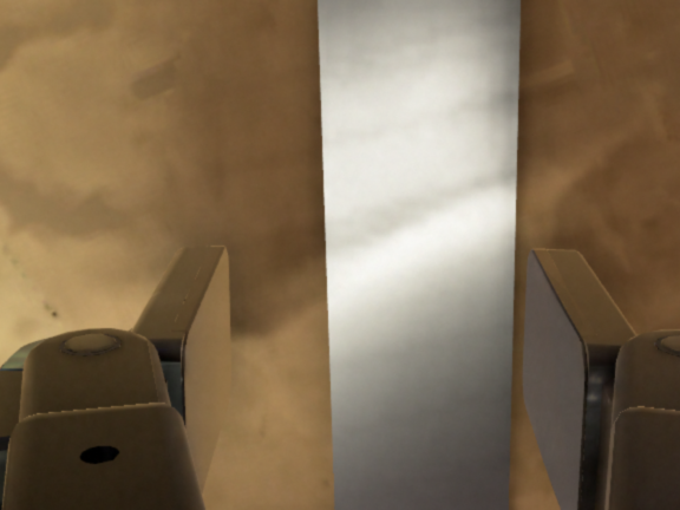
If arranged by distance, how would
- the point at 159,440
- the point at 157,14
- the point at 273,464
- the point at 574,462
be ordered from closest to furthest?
the point at 159,440 < the point at 574,462 < the point at 157,14 < the point at 273,464

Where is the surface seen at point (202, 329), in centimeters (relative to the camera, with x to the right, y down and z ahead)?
(-1.5, 0.8, 11.7)

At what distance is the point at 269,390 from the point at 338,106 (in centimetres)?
4.3

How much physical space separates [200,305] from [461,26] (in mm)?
52

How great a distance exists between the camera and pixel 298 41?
0.463 ft

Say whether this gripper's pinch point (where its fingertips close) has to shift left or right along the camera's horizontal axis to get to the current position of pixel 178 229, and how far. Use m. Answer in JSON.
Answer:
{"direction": "left", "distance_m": 0.028}

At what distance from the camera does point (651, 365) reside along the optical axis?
0.301 ft

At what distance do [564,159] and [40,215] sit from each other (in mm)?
73

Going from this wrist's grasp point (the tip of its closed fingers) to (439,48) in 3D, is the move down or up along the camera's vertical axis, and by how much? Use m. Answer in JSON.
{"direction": "up", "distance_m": 0.035}

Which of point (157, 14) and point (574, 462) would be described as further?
point (157, 14)

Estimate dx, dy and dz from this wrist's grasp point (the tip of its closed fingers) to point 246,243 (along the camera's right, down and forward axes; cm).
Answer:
(-1.8, -1.0, 0.5)

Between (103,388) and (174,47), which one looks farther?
(174,47)

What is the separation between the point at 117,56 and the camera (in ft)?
0.465

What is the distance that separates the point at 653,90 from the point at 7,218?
90mm

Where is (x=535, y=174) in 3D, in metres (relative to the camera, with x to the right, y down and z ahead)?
(0.027, -0.011, 0.146)

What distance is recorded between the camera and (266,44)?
0.141m

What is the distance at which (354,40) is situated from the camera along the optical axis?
139 millimetres

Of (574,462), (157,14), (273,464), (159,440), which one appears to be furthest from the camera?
(273,464)

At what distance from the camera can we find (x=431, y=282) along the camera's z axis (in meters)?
0.149

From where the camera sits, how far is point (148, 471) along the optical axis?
66 millimetres

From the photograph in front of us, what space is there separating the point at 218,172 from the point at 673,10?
6.4 centimetres

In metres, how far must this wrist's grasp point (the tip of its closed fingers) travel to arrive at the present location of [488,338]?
0.018

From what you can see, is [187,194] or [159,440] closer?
[159,440]

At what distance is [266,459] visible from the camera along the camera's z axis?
0.160m

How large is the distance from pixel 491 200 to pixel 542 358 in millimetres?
27

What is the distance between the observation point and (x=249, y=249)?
0.492 ft

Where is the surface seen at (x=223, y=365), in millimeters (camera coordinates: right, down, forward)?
(-15, 14, 137)
